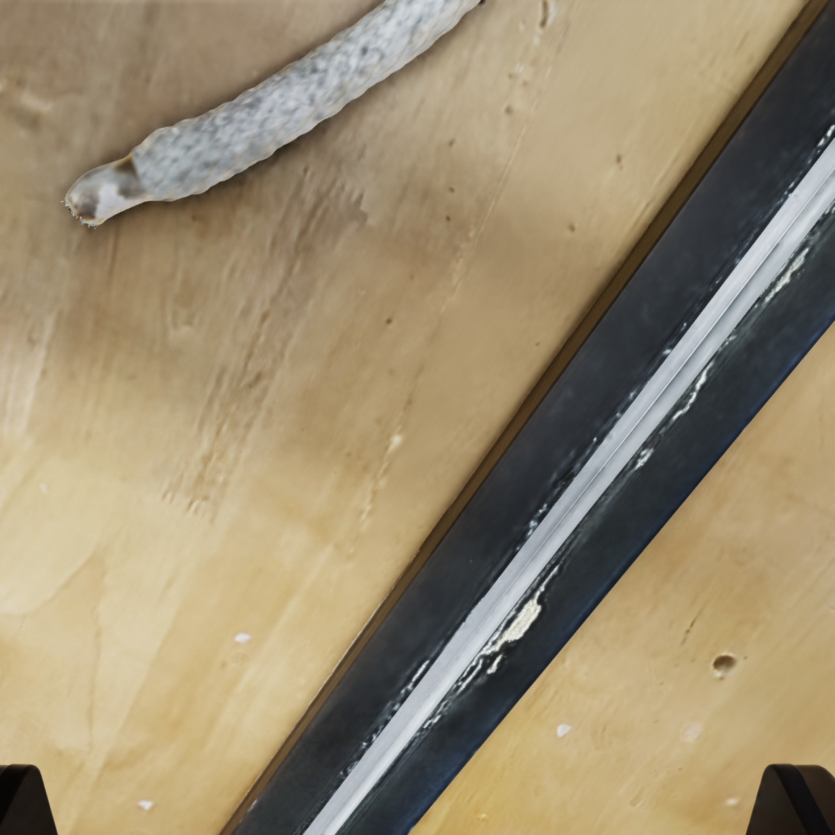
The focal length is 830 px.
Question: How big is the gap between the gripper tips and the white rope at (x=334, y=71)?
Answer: Estimated at 7.4 inches.

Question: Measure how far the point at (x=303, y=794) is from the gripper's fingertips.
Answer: My estimate: 10.9 inches.

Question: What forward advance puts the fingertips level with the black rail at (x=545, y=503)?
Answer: 6.8 inches more.

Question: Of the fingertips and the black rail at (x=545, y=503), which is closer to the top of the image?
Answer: The black rail at (x=545, y=503) is nearer the top of the image than the fingertips.

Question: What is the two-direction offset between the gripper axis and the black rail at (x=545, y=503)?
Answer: Move the gripper 1.9 inches right and 3.1 inches down.

